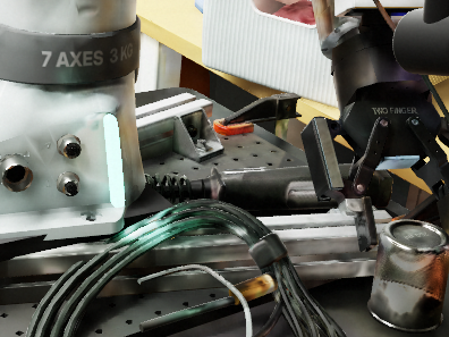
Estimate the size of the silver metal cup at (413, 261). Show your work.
Physical size ≈ 8.7 cm
Opposite edges: (401, 332), (421, 221)
Size in pixels = sqrt((421 - 401)^2 + (332 - 221)^2) = 113 px
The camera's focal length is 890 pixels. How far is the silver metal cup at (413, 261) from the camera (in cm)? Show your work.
Distance = focal length * physical size / size in pixels = 890 * 8.7 / 113 = 68.5 cm
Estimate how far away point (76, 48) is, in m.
0.621
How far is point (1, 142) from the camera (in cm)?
62.3
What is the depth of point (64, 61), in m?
0.622
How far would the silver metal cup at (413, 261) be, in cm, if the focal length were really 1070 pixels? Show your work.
Distance = focal length * physical size / size in pixels = 1070 * 8.7 / 113 = 82.4 cm
